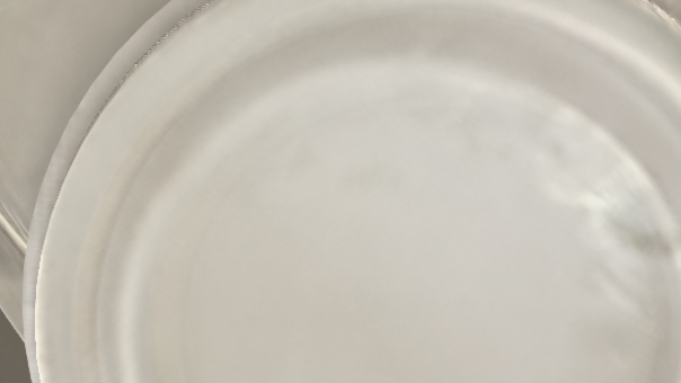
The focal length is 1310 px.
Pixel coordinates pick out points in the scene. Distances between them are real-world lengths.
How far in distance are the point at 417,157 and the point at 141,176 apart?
44mm

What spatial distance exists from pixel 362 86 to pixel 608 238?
47 millimetres

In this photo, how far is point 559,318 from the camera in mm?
216

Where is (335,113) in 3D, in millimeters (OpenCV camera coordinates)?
(-1, -12, 209)

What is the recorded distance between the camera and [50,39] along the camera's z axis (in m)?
0.24

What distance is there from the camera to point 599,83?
0.20m

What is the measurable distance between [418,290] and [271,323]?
0.03 metres

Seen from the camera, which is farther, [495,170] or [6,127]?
[6,127]

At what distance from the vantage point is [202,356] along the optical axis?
221 millimetres

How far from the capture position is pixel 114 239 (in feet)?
0.70

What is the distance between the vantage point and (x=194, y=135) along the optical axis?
0.684 feet

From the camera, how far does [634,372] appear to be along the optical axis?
0.713 ft

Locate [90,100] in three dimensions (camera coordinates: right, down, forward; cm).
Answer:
(-4.1, -1.5, 21.5)

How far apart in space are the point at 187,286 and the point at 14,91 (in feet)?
0.18

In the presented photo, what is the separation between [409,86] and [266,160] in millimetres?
26

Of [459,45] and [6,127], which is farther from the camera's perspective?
[6,127]

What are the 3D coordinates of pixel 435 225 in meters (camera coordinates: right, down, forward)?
(0.016, 0.006, 0.213)

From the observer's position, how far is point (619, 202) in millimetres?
210

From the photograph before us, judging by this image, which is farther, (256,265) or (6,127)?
(6,127)

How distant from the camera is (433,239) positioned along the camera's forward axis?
21.4 centimetres
